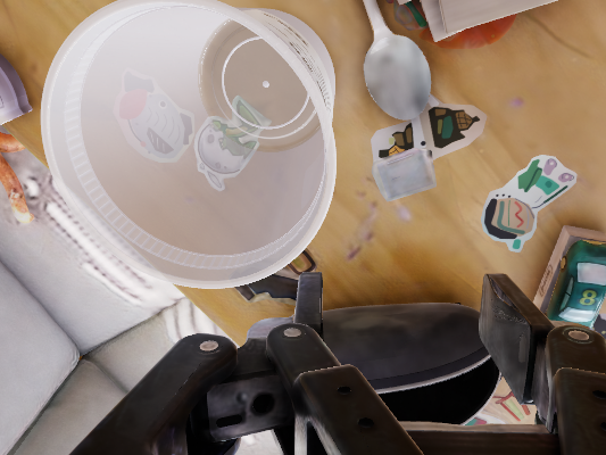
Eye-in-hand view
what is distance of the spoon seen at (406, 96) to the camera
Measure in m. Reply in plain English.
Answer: The distance between the lens and the spoon seen at (406, 96) is 0.303 m.
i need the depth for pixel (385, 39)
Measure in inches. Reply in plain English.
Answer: In this image, the depth of pixel (385, 39) is roughly 11.7 in.
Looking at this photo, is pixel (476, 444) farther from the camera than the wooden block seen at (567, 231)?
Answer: Nope.
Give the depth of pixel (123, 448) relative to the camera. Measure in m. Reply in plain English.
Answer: The camera sees pixel (123, 448) at a depth of 0.085 m.
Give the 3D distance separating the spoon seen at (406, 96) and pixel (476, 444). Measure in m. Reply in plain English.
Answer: Straight-line distance, the spoon seen at (406, 96) to pixel (476, 444): 0.243 m.
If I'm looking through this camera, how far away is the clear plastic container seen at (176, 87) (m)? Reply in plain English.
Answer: Relative to the camera, the clear plastic container seen at (176, 87) sits at a depth of 0.300 m.
